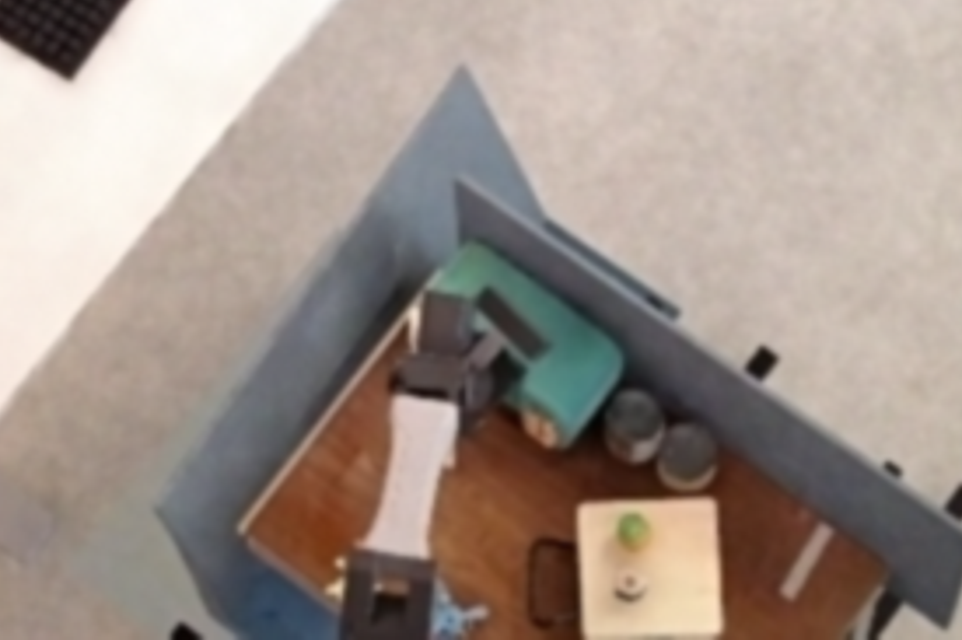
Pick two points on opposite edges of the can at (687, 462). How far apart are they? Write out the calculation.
True size ≈ 7.5 cm
Opposite edges: (687, 423), (687, 492)
Size in the image = 492 - 423 = 69 px
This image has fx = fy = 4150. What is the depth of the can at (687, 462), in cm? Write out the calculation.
Depth = focal length * true size / size in the image = 4150 * 7.5 / 69 = 451.1 cm
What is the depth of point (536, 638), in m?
4.508
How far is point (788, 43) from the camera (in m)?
5.451
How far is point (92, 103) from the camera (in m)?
4.721
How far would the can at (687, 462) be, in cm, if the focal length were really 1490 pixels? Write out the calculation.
Depth = focal length * true size / size in the image = 1490 * 7.5 / 69 = 162.0 cm
